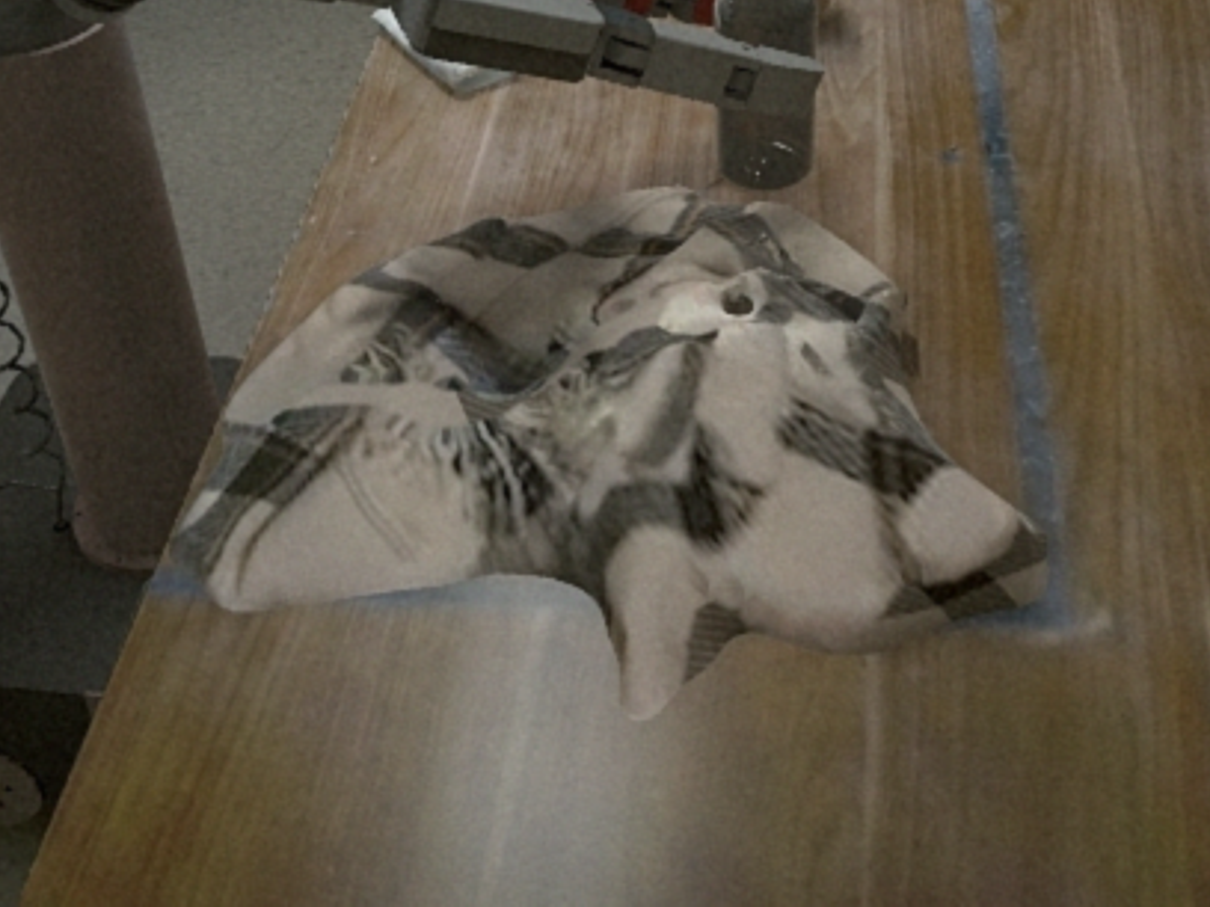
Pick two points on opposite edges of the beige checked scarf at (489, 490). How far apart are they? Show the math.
Actual span ≈ 41.5 cm
Edge pixels: (190, 576), (904, 371)
Apparent span = √((904 - 190)² + (576 - 371)²) = 743 px
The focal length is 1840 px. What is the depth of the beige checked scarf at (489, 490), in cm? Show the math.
Depth = focal length · actual span / apparent span = 1840 · 41.5 / 743 = 102.8 cm
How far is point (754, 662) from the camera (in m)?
0.940
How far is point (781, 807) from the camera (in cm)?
87.1
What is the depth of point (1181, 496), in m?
1.015
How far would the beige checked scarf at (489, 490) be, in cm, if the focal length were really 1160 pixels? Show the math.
Depth = focal length · actual span / apparent span = 1160 · 41.5 / 743 = 64.8 cm
